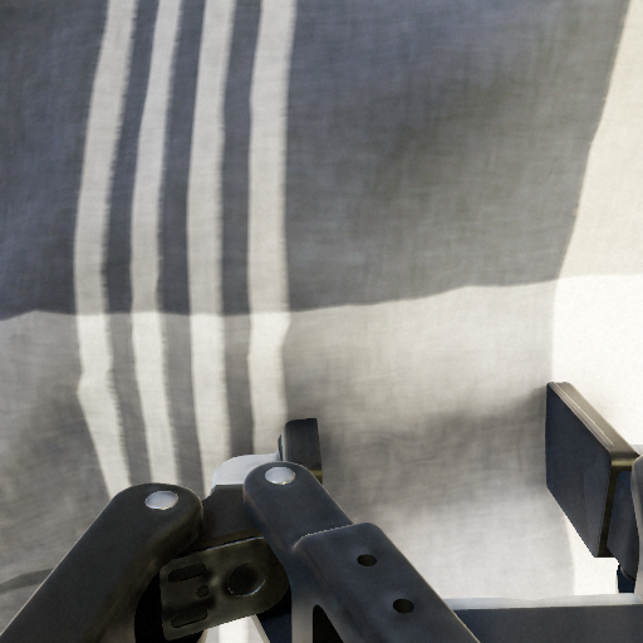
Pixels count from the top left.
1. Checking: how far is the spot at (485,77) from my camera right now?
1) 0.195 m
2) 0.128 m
2) 0.128 m
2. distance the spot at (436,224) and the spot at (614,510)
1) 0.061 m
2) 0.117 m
1) 0.061 m
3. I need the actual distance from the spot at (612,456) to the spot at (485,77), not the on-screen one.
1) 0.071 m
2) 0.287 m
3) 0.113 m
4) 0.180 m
1) 0.071 m
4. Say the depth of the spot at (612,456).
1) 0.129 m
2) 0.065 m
1) 0.129 m
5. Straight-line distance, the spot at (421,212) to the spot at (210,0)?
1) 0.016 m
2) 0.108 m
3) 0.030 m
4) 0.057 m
4) 0.057 m
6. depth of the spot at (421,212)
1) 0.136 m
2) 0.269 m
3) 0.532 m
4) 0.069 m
1) 0.136 m
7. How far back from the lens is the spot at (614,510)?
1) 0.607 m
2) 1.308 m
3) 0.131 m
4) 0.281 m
3) 0.131 m
